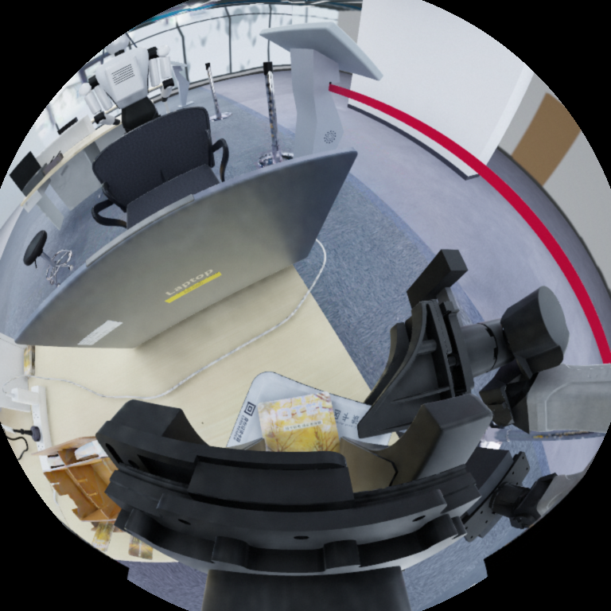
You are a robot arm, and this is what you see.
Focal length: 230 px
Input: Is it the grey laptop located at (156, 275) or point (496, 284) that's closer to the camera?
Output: the grey laptop located at (156, 275)
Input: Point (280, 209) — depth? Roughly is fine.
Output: about 19 cm
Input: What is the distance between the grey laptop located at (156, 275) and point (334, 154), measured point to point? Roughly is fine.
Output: about 18 cm
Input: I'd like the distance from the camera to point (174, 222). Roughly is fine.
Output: about 12 cm
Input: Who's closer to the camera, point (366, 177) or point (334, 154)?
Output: point (334, 154)
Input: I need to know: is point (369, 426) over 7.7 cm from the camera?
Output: yes
